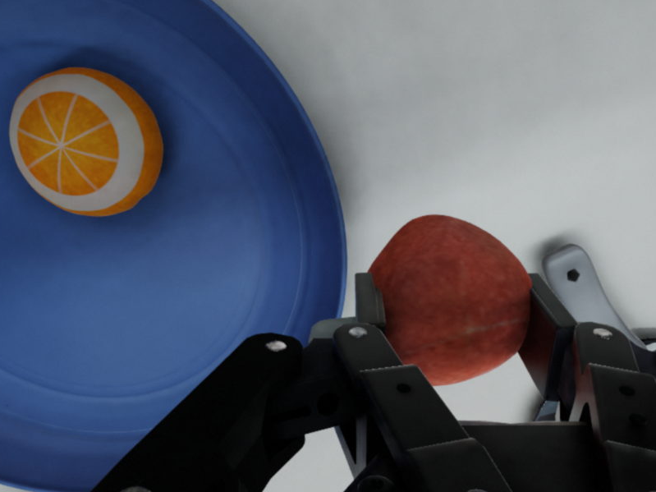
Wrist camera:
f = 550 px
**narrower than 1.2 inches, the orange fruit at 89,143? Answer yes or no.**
No

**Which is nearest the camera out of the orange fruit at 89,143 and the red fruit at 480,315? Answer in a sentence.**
Looking at the orange fruit at 89,143 and the red fruit at 480,315, the camera sits closer to the red fruit.

